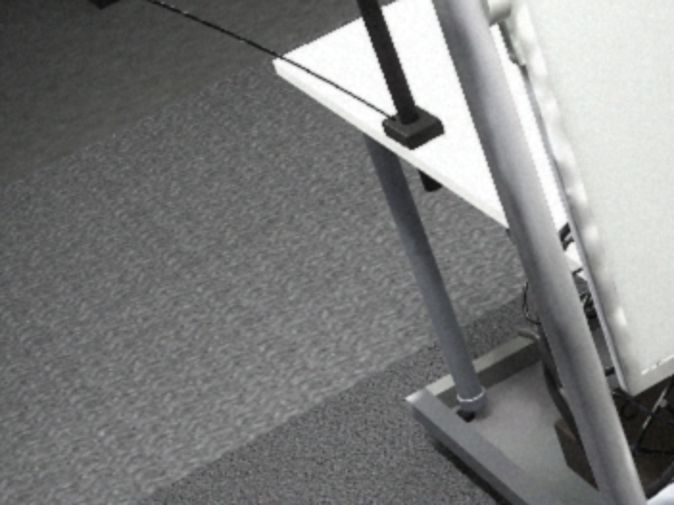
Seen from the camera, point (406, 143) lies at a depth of 3.4m.
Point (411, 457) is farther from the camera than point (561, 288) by 2.0m.
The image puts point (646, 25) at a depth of 2.1m.
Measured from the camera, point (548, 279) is 2.2m away.
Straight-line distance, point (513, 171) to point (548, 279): 0.1m.
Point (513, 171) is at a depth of 2.1m.
